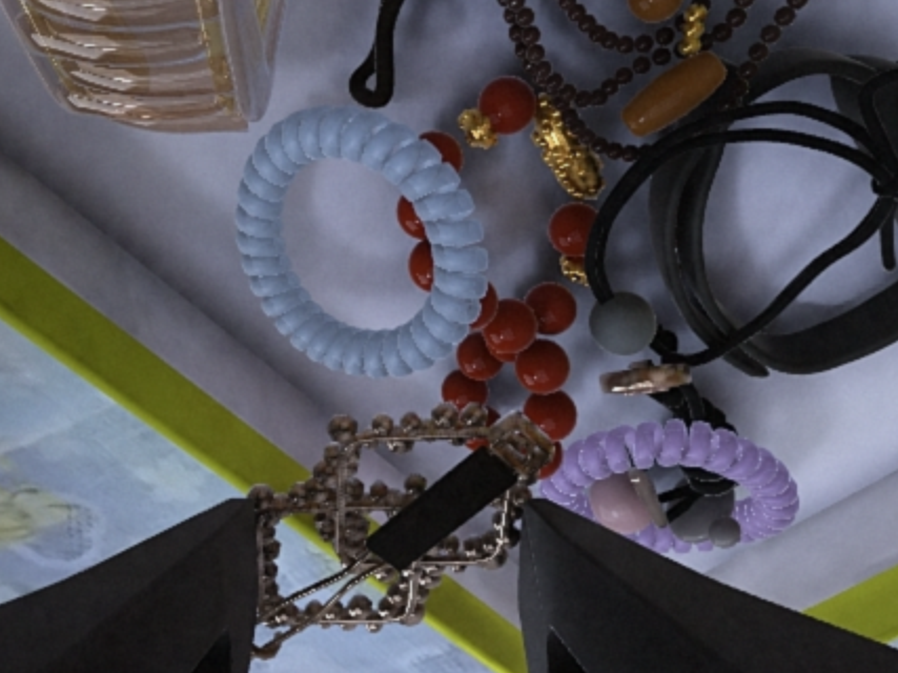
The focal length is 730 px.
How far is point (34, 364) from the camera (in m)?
0.170
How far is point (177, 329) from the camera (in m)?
0.153
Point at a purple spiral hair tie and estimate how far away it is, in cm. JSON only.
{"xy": [772, 512], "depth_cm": 15.7}
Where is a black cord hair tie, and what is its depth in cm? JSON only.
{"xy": [617, 316], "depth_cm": 13.6}
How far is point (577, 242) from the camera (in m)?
0.137
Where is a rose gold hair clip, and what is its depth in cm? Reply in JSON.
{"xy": [453, 501], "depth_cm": 7.6}
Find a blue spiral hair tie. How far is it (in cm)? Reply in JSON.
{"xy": [396, 358], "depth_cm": 13.3}
